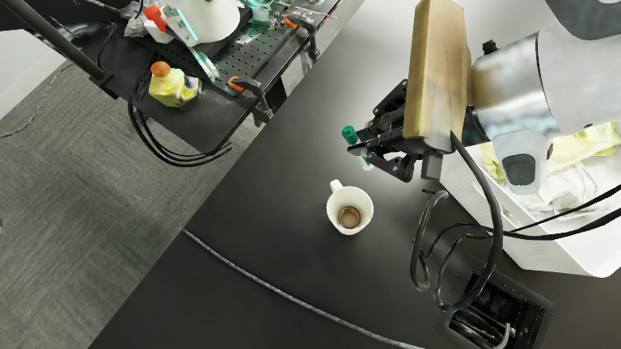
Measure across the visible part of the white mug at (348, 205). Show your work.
True span ≈ 8.6 cm
Endpoints: (339, 231), (355, 187)
Apparent span = sqrt((355 - 339)^2 + (231 - 187)^2) = 47 px
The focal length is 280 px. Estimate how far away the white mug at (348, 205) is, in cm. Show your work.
Distance = focal length * true span / apparent span = 280 * 8.6 / 47 = 51.2 cm
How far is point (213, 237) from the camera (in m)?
0.611
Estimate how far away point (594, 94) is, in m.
0.185
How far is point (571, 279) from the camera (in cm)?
51.2
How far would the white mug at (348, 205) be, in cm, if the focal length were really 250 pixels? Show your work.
Distance = focal length * true span / apparent span = 250 * 8.6 / 47 = 45.7 cm
